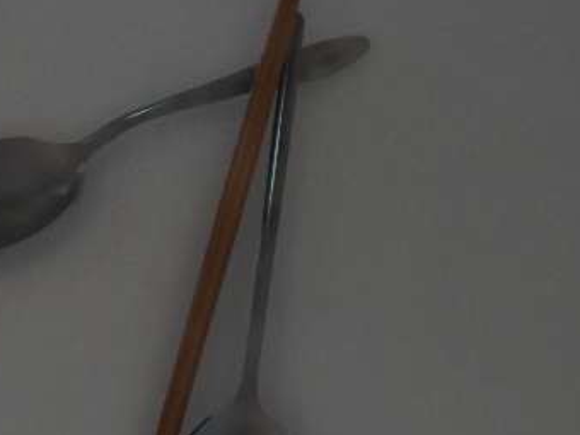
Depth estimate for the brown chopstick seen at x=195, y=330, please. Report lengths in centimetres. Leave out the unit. 14.0
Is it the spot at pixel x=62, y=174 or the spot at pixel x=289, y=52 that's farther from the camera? spot at pixel x=289, y=52
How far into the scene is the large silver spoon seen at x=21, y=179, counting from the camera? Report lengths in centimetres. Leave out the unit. 16.8
